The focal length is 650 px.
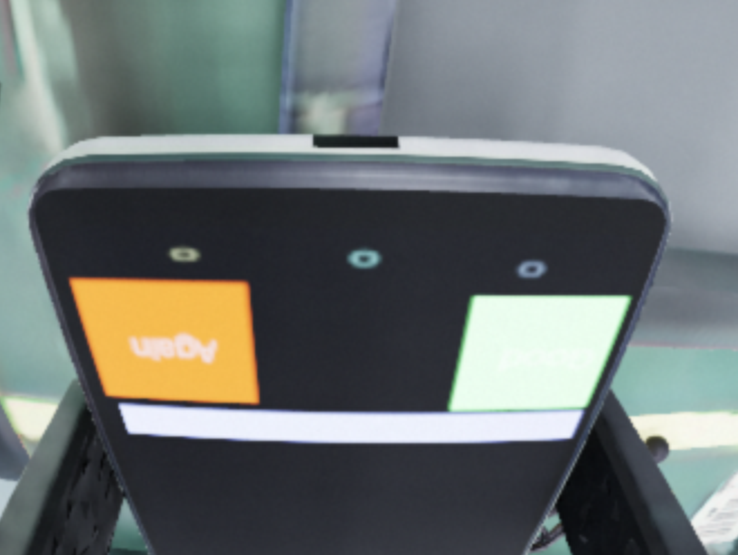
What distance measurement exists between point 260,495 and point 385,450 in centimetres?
2.3

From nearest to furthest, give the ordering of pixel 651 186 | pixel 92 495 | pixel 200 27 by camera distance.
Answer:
pixel 651 186
pixel 92 495
pixel 200 27

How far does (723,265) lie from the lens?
0.136 meters

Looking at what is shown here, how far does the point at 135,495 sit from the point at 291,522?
26mm

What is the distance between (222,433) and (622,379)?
0.422 ft

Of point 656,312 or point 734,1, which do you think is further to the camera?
point 656,312

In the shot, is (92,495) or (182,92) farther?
(182,92)

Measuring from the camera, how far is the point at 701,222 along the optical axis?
0.135 m

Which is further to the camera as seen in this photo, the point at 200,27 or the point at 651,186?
the point at 200,27

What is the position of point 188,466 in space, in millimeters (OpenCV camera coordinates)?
(-27, 29, 93)

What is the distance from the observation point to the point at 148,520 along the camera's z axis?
0.340ft

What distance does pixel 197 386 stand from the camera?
81mm

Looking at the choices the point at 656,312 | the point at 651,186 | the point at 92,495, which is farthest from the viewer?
the point at 656,312

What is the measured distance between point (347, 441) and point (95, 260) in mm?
43

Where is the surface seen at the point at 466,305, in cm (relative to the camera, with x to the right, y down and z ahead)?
(1.1, 0.3, 7.4)

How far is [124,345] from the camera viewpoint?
3.01 inches

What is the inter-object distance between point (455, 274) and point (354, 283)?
1.1 cm

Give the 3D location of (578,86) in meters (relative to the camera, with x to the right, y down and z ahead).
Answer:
(0.039, -0.035, 0.114)

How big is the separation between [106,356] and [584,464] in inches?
2.83

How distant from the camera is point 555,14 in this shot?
0.106 metres

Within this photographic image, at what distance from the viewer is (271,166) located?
0.063 meters

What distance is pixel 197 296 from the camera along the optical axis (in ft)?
0.236

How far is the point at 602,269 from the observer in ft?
0.235
